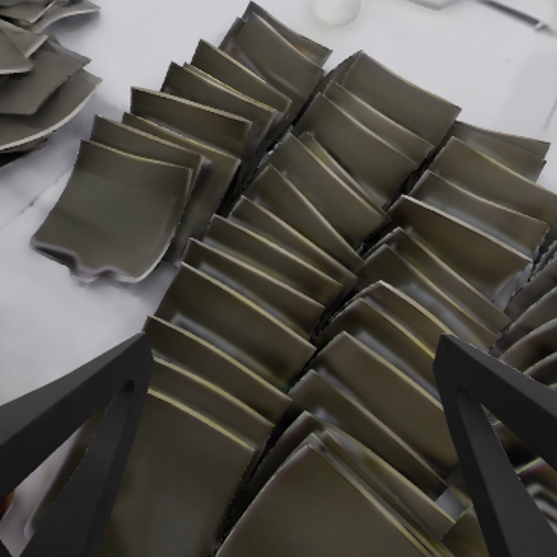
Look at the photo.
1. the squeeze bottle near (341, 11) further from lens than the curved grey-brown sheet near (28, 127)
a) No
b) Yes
b
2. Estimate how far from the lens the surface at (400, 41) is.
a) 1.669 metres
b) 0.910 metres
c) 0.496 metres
c
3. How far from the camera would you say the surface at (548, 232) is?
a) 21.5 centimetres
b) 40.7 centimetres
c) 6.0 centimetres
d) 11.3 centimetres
b
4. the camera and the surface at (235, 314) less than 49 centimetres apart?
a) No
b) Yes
b
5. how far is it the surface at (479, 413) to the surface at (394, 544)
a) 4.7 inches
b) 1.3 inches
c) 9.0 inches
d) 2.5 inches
c
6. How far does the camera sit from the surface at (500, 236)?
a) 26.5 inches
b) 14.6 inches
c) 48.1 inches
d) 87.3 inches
b
